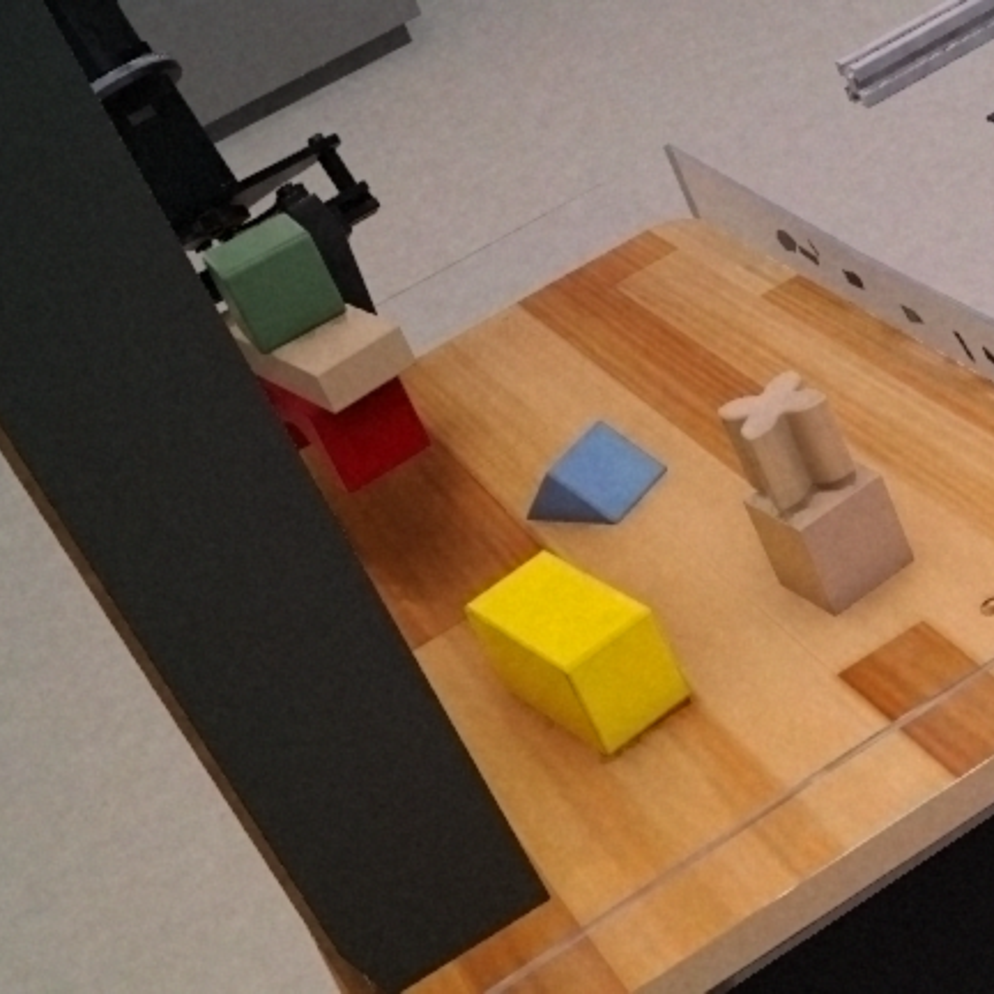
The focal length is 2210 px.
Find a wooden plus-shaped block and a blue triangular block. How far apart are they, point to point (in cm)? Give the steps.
Wooden plus-shaped block: at (811, 442), depth ≈ 58.5 cm
Blue triangular block: at (576, 482), depth ≈ 68.5 cm
Difference in the image plane ≈ 7.4 cm
Depth difference = 68.5 − 58.5 = 10.0 cm
Total distance = √(difference in the image plane² + depth difference²) = √(7.4² + 10.0²) = 12.4 cm
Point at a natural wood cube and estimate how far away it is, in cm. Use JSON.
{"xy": [824, 564], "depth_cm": 59.0}
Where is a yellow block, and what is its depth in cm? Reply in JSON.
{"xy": [557, 622], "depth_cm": 58.4}
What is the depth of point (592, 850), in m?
0.550
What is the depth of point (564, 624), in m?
0.582
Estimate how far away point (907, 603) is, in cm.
59.1
